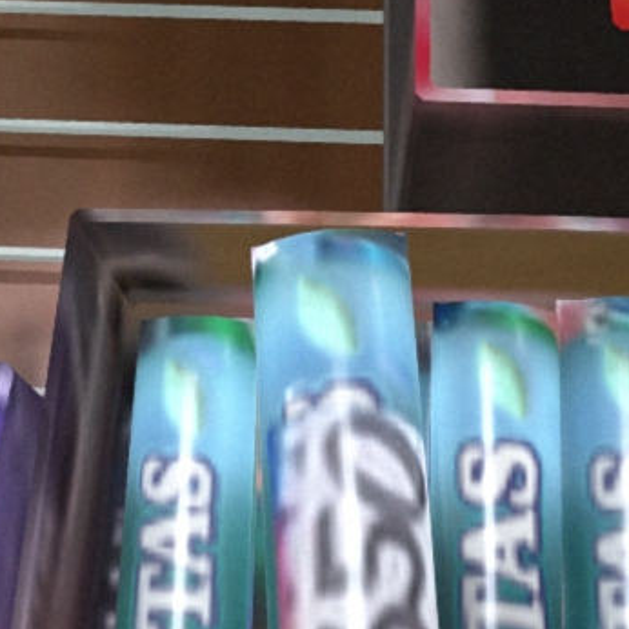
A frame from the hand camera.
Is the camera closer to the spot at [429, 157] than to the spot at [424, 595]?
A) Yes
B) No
B

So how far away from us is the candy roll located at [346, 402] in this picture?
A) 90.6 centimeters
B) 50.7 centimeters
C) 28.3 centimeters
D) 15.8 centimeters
D

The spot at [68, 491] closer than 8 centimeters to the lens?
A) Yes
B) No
B

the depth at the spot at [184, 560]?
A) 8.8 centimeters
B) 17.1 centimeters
B

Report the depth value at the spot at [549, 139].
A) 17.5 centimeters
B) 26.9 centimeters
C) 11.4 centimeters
A

